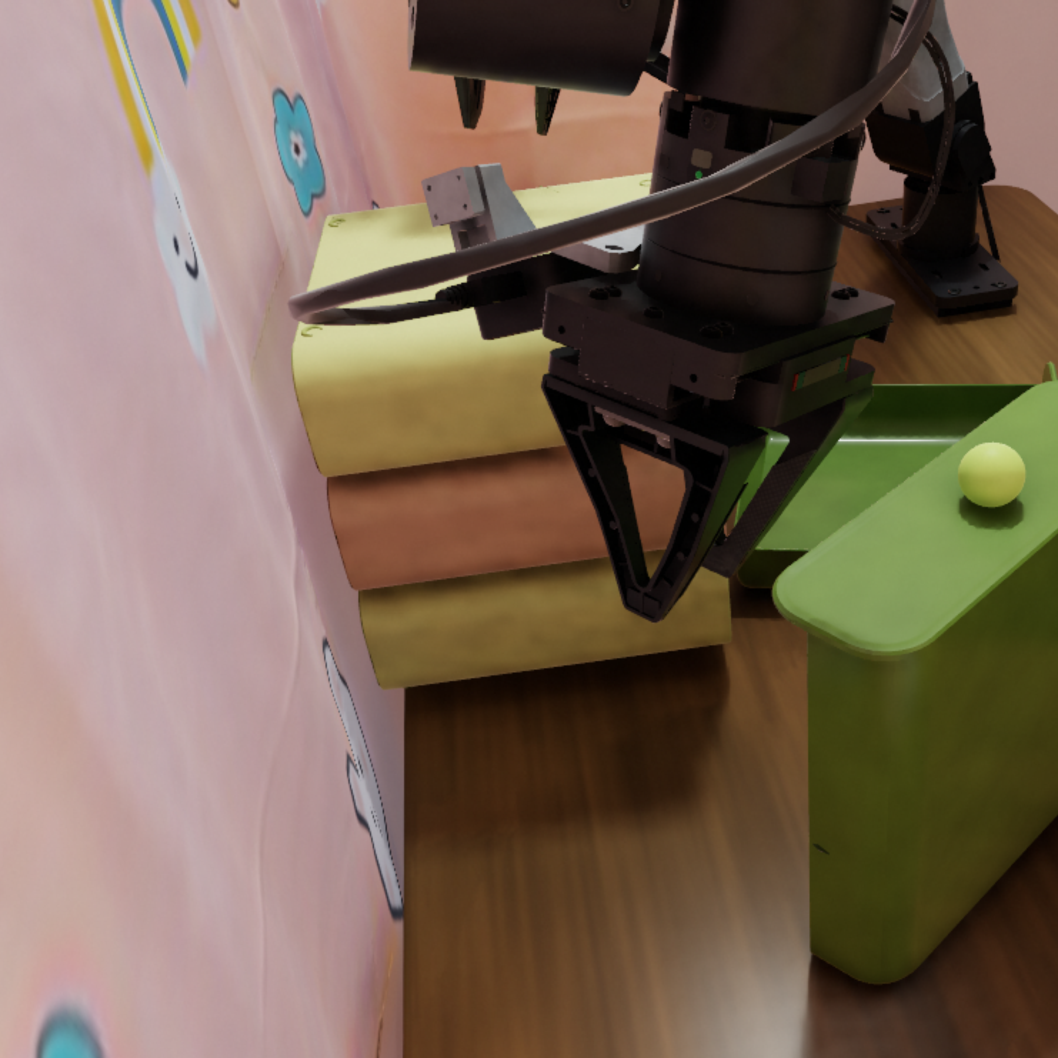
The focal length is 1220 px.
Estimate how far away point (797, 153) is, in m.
0.242
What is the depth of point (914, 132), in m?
0.955
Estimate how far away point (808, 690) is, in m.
0.439
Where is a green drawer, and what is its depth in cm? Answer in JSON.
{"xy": [941, 716], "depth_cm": 43.3}
